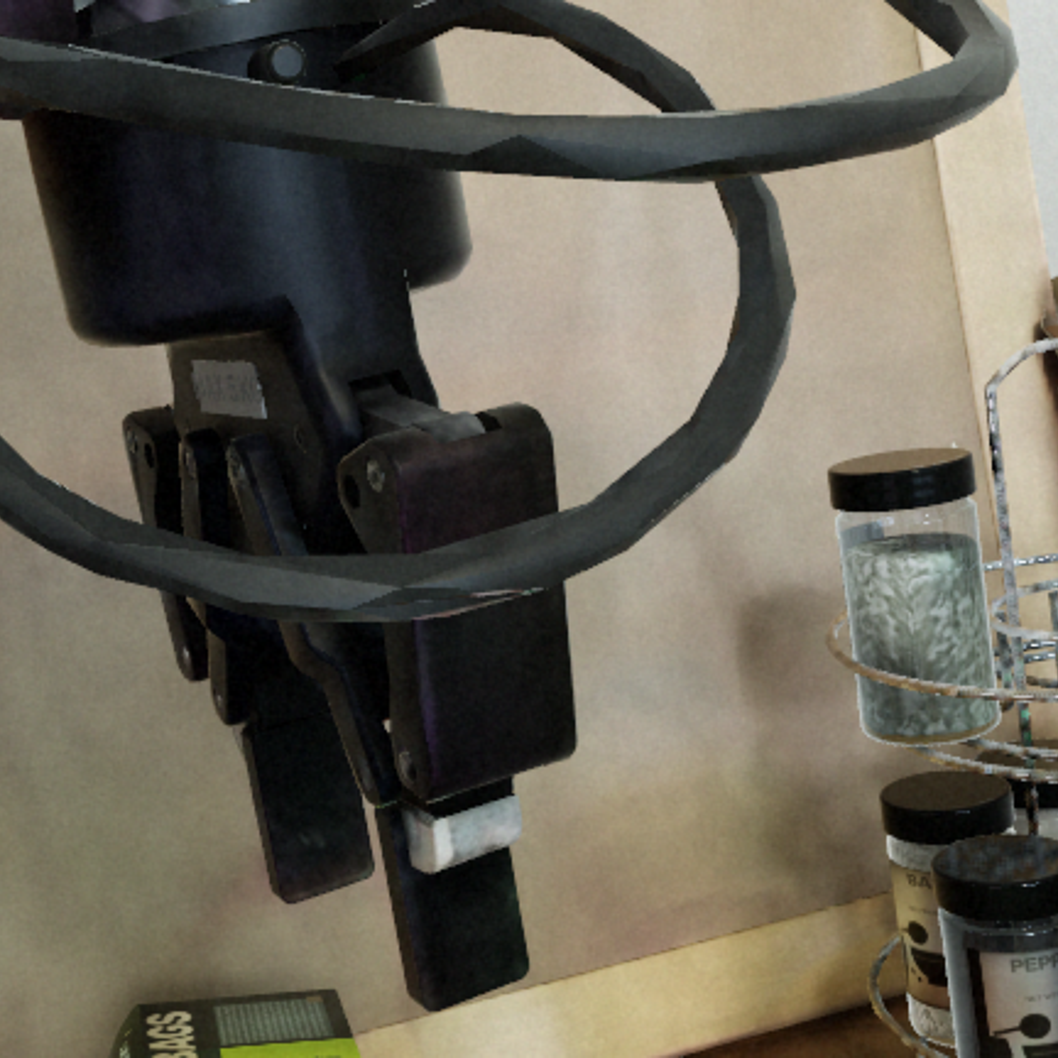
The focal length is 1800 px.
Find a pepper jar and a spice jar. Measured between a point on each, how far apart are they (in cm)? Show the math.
Pepper jar: pixel (1000, 985), depth ≈ 55.8 cm
Spice jar: pixel (929, 611), depth ≈ 56.4 cm
Gap across the image ≈ 11.8 cm
Depth gap = 56.4 - 55.8 = 0.6 cm
Straight-line distance = √(gap across the image² + depth gap²) = √(11.8² + 0.6²) = 11.8 cm
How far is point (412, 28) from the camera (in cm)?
25.4
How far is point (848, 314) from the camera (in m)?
0.705
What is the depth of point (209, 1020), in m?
0.606
